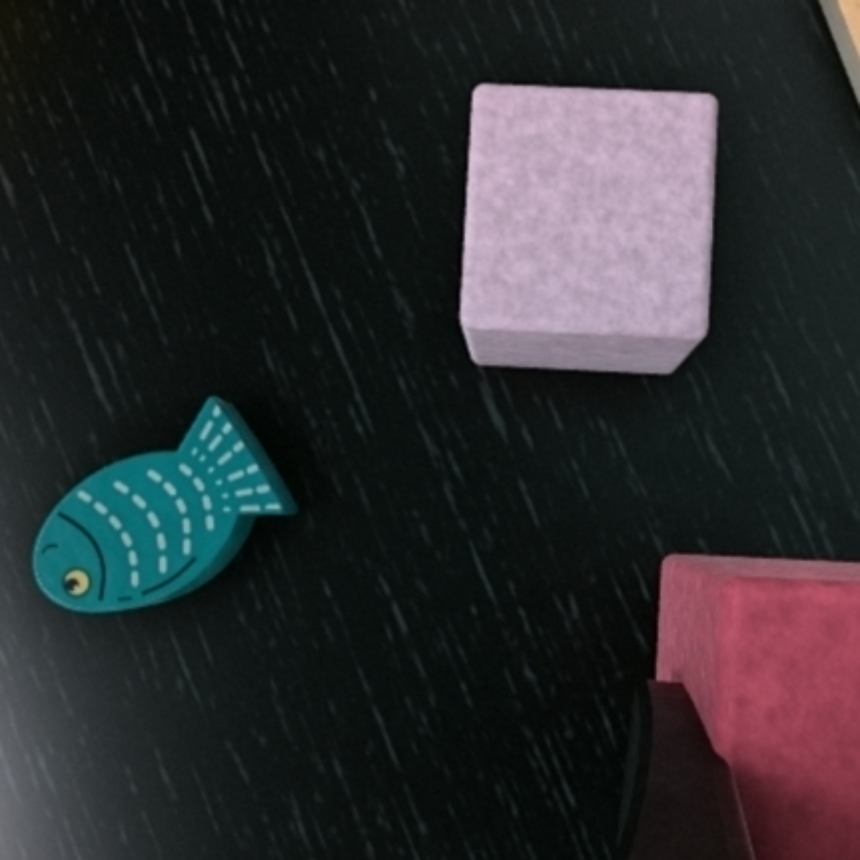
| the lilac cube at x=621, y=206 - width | 3.4 centimetres |
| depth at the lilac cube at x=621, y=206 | 14.7 centimetres |
